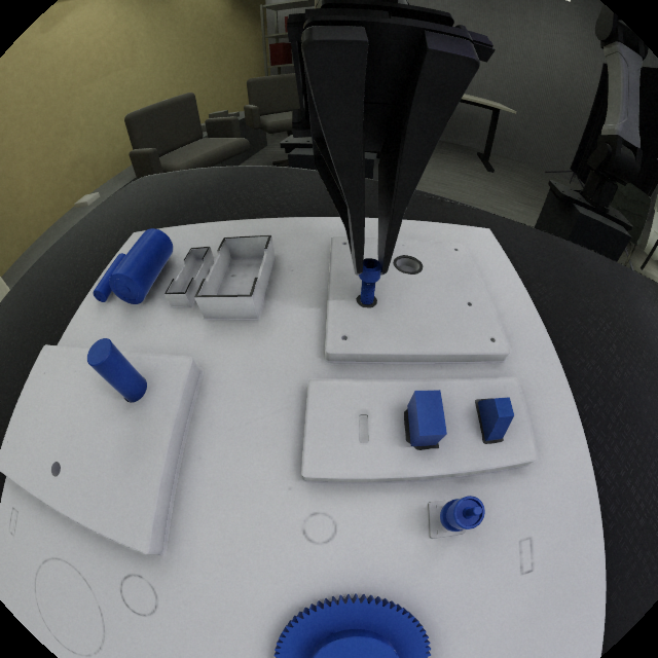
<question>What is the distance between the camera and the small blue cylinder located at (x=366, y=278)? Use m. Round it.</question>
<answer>0.16 m</answer>
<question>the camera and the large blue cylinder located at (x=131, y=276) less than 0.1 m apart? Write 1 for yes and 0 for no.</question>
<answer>0</answer>
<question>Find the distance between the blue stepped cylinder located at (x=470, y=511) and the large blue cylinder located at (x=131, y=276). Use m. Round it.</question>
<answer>0.24 m</answer>
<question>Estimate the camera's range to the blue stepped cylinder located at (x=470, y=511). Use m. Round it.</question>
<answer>0.08 m</answer>
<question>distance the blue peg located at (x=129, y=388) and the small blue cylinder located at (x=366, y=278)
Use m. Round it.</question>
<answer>0.14 m</answer>
